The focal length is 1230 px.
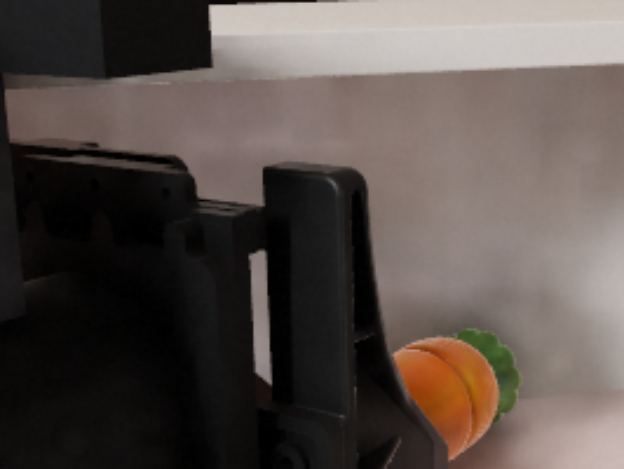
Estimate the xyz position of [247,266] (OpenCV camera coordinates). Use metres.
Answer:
(-0.013, 0.006, 0.243)

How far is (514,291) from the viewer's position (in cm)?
41.1

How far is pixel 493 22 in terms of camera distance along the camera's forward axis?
295 mm

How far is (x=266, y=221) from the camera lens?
25.7 centimetres

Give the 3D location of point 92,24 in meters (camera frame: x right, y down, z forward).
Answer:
(-0.034, -0.033, 0.198)

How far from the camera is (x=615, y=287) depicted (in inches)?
16.37

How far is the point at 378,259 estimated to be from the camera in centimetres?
40.1

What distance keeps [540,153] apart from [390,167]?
5.1cm

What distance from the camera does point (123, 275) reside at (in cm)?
25.1

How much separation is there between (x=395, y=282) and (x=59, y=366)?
19.0cm

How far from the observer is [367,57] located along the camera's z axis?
0.285m

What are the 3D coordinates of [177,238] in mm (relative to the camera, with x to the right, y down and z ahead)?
(-26, 1, 240)

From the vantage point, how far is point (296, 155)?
1.276 ft

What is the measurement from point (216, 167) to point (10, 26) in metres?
0.179

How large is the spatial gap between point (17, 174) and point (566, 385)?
0.730 feet

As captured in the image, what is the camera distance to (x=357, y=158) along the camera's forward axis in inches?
15.44
